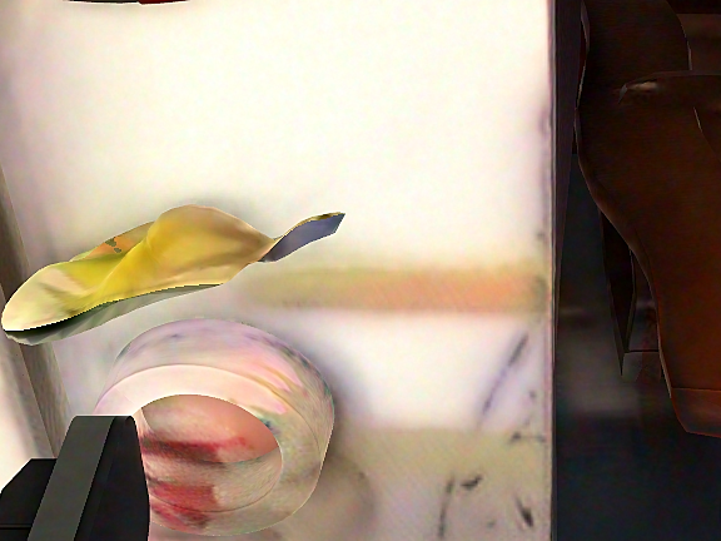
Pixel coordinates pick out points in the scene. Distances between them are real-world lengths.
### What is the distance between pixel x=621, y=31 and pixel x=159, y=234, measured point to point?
507 millimetres.

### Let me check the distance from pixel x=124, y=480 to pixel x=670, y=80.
652 millimetres.

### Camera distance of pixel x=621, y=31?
791 millimetres.

